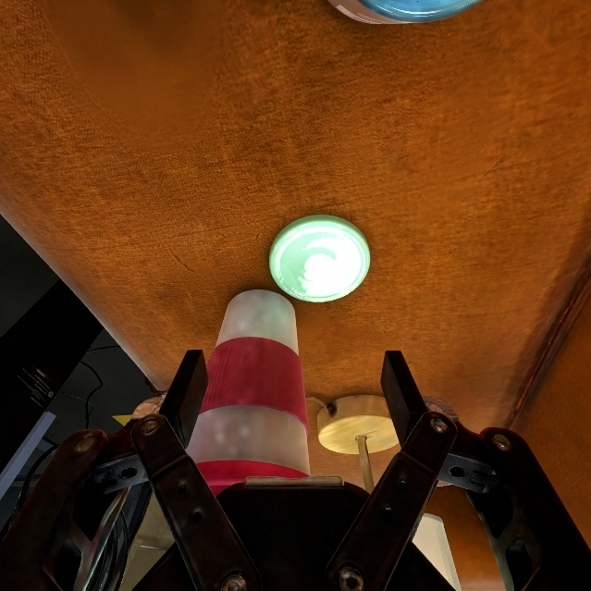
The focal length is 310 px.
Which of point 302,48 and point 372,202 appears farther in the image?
point 372,202

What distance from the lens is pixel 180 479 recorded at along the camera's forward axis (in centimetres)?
8.5

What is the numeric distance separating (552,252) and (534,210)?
5.8cm

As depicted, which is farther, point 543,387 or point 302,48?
point 543,387

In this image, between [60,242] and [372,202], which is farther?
[60,242]

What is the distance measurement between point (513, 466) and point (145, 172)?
0.839ft

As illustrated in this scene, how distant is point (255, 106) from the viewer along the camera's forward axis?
192 mm

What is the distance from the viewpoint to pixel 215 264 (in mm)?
273

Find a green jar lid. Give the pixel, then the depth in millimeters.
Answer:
(320,270), 263 millimeters

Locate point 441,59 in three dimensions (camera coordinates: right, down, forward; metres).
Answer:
(0.083, -0.134, 0.176)

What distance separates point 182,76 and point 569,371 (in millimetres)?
413

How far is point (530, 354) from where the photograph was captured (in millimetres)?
387

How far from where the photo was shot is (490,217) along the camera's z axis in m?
0.242

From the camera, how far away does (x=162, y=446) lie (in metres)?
0.098

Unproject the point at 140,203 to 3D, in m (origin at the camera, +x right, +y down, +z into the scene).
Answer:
(-0.119, -0.070, 0.237)

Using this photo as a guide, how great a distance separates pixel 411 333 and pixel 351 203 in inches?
6.73

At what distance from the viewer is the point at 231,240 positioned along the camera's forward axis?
25.6 cm

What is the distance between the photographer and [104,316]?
0.354 metres
